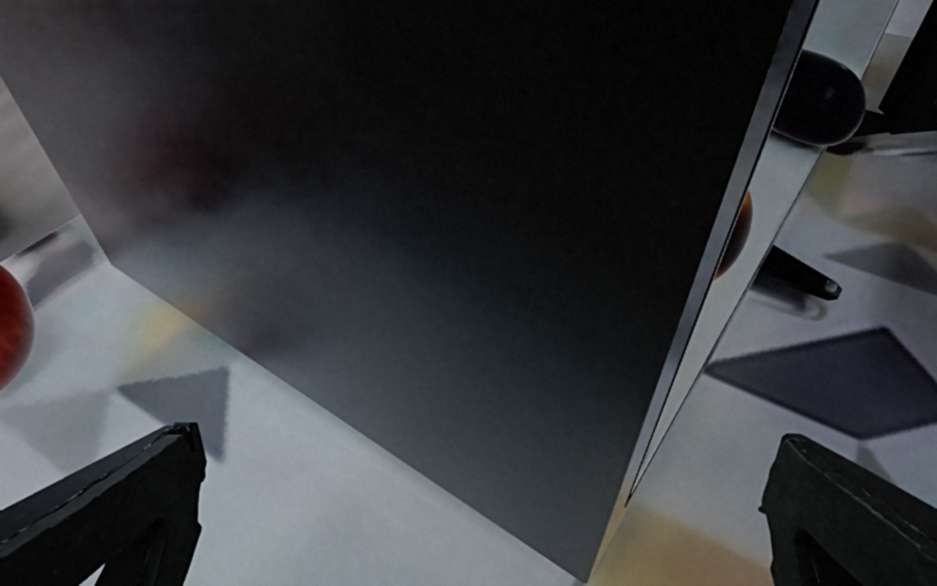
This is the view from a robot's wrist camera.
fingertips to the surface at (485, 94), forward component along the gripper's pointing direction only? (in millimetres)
Roughly 54 millimetres
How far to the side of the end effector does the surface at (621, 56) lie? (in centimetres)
Right by 2.2 centimetres
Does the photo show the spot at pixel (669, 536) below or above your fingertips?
Below
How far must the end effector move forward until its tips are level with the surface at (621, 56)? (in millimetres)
Roughly 36 millimetres
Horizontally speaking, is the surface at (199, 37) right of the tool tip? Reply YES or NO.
NO
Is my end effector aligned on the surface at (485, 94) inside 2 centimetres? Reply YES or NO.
NO
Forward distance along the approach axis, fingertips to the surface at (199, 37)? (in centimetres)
Roughly 10.6 centimetres
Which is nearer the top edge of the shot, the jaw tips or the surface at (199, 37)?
The surface at (199, 37)
